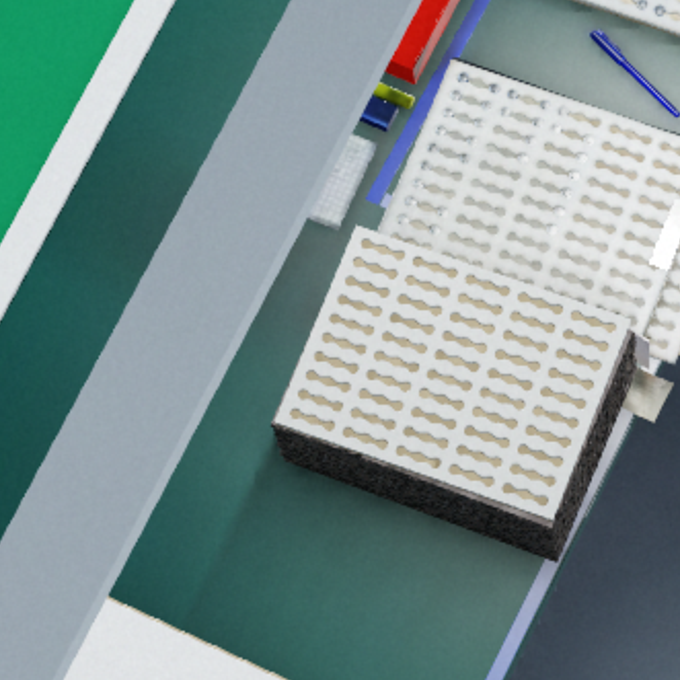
From the viewpoint of this photo, the point at (543,331) is 4.32 m away.
From where the picture was taken, the point at (391,227) is about 4.50 m away.
The point at (664,29) lies at a distance from the point at (114,516) of about 1.55 m.
When the point at (114,516) and the point at (631,327) are compared by camera distance, the farther is the point at (631,327).
The depth of the point at (664,29) is 4.58 m.
From the viewpoint of this photo, the point at (212,656) is 4.37 m away.
